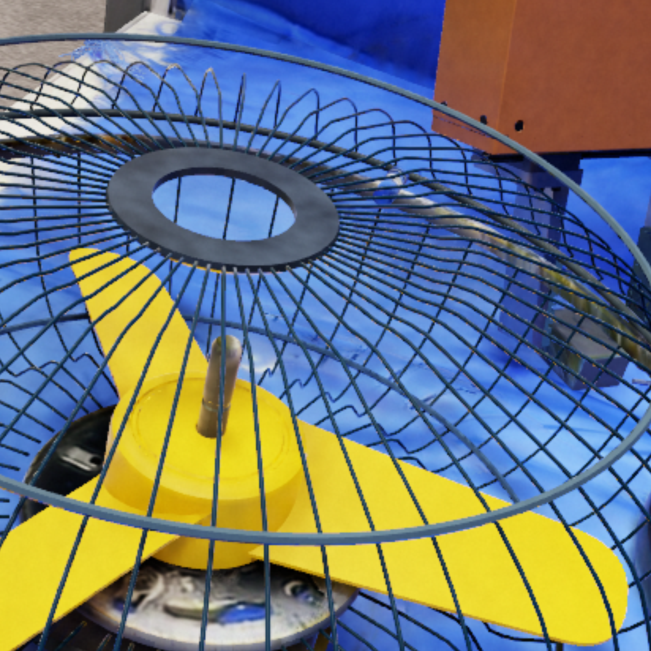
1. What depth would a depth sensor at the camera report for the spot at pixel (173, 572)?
Approx. 30.2 centimeters
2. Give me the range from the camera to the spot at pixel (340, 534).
Approx. 20.2 centimeters
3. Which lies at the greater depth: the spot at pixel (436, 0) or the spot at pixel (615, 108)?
The spot at pixel (436, 0)
